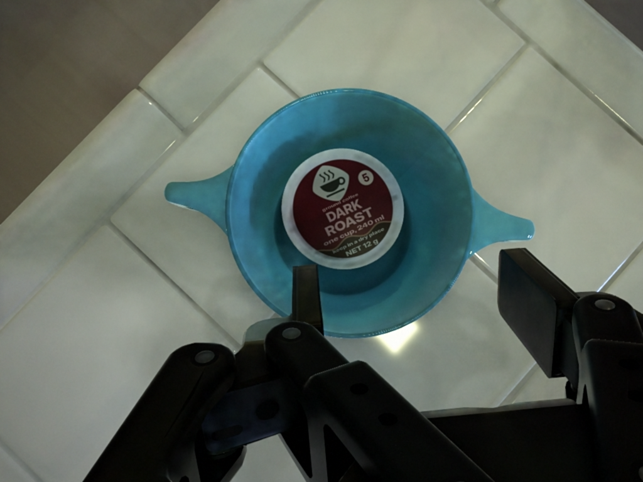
How does the arm need to move the fingertips, in the gripper frame, to reach the coffee pod? Answer in a sentence.
Expressed in the hand's own frame, the displacement to the coffee pod is 0.6 centimetres left, 0.7 centimetres up and 6.2 centimetres forward.
sideways offset the surface at 340,345 vs gripper
Answer in a sentence.
The horizontal offset in the image from the tool tip to the surface at 340,345 is 1.2 centimetres left.
From this vantage point, how far off is the surface at 340,345? Answer in a sentence.
The distance between the lens and the surface at 340,345 is 27.2 centimetres.
With depth held fixed, what translation aligns the gripper with the surface at 282,95? Answer in a sentence.
To center the surface at 282,95 on the tool axis, the gripper moves 3.8 centimetres left and 4.3 centimetres up.
Figure out whether the surface at 493,349 lies left or right of the hand. Answer in a sentence.
Measured against the claw, the surface at 493,349 lies right.
